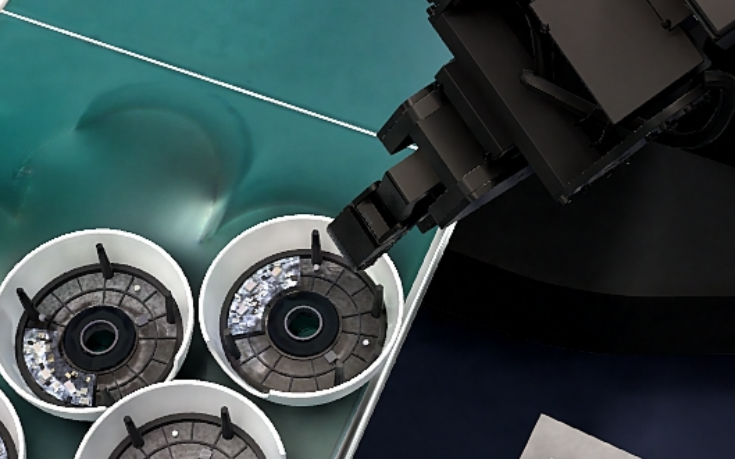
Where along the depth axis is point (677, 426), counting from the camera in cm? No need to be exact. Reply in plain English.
About 155 cm from the camera.
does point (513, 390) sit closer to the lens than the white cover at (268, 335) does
Nope
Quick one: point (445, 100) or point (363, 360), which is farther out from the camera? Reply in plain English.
It's point (363, 360).
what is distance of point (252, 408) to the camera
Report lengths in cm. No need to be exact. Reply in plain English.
About 73 cm from the camera.
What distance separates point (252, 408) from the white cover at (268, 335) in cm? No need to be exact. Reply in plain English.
approx 6 cm
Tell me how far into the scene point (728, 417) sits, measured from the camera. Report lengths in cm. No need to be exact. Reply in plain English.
About 156 cm from the camera.
